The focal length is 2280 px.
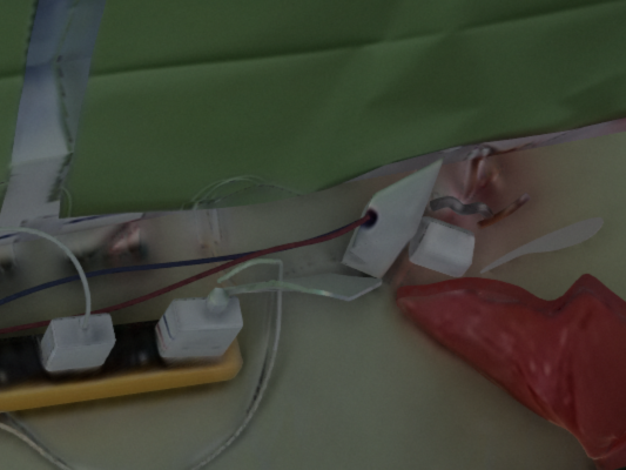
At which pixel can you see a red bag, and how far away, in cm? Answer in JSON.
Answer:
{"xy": [564, 355], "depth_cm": 153.5}

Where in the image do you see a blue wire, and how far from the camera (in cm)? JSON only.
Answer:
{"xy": [202, 261], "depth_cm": 151.0}

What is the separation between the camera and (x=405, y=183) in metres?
1.539

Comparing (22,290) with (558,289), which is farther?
(558,289)

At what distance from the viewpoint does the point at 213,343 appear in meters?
1.478

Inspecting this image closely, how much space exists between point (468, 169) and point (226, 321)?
28.1cm

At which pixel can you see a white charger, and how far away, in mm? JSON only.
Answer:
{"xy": [214, 328], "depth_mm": 1451}

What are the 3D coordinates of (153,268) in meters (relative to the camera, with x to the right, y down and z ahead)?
(-0.105, 0.022, 1.504)

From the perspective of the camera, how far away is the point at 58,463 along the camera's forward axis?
1.469 metres

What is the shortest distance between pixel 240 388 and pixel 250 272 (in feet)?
0.285

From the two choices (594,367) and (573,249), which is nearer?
(594,367)

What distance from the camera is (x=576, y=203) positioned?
1668 millimetres

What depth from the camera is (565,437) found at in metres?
1.585

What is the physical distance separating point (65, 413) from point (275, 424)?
14.2 cm

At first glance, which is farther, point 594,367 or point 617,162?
point 617,162

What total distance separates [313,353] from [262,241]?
87mm

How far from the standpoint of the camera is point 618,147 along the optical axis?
5.577 ft

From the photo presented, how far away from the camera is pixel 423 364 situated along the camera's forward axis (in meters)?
1.577

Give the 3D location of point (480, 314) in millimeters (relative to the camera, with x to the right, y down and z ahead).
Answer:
(116, 55, 1571)

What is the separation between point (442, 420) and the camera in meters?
1.564

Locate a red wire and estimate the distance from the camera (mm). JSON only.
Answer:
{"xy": [365, 217], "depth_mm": 1521}

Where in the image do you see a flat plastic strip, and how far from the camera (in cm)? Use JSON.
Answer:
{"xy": [329, 286], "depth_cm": 154.5}
